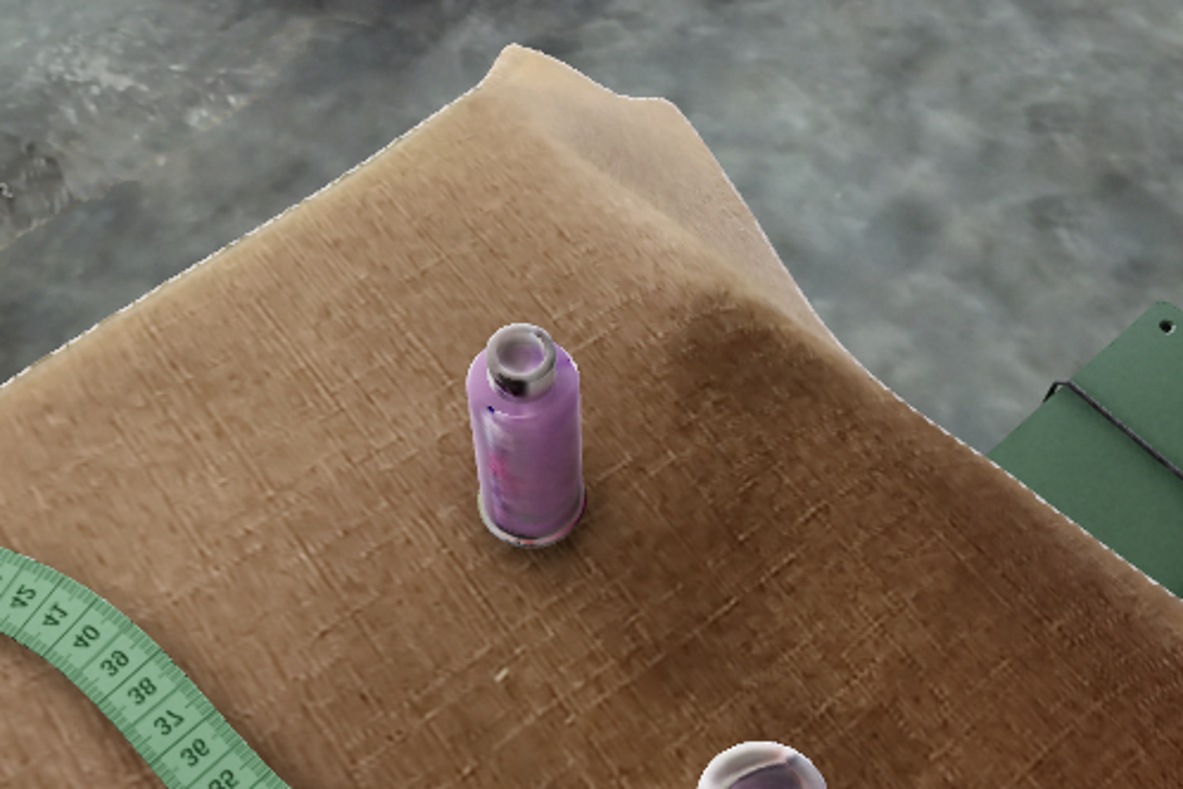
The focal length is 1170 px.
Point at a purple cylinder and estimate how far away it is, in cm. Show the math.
Location: (552, 493)
Endpoints: (472, 439), (581, 432)
Apparent span = √((581 - 472)² + (439 - 432)²) = 109 px
Physical span ≈ 2.4 cm
Depth = focal length × physical span / apparent span = 1170 × 2.4 / 109 = 25.8 cm
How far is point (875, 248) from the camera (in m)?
1.270
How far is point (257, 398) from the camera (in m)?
0.309
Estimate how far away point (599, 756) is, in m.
0.275
